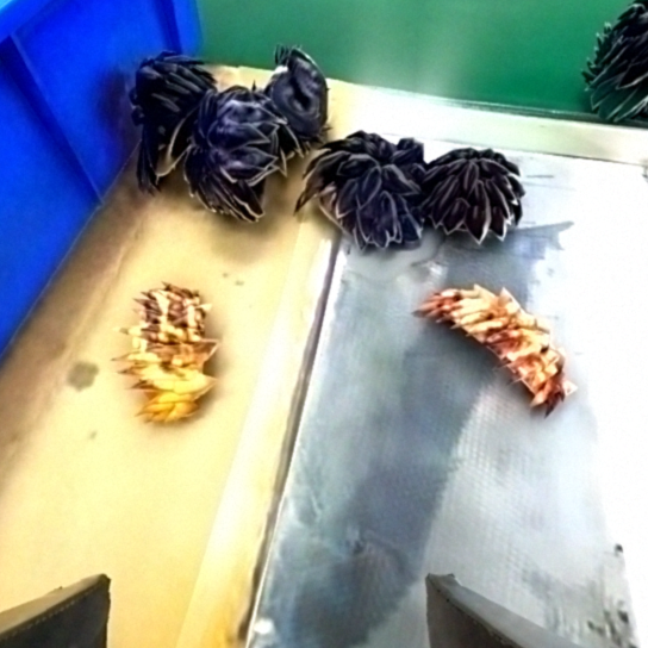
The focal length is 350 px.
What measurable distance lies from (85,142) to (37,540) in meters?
0.182

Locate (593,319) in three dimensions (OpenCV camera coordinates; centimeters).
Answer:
(12.9, -0.3, 18.4)

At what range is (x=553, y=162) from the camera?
236mm

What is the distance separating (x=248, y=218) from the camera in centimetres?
17.6

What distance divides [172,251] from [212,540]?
13.7 centimetres

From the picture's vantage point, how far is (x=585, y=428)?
16.0cm

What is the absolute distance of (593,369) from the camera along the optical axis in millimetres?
172

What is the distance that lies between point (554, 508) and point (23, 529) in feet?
0.655

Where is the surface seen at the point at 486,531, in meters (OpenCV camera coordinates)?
(0.058, 0.077, 0.139)

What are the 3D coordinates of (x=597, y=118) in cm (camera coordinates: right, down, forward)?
(18.8, -14.6, 26.1)

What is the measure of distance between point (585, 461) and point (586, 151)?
20.2 cm

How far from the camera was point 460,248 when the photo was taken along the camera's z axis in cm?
19.9

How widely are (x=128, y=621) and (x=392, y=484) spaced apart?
0.103 meters

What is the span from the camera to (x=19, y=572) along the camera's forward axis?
0.393 ft

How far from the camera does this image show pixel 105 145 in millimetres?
188

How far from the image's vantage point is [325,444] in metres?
0.148

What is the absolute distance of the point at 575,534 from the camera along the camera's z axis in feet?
0.465
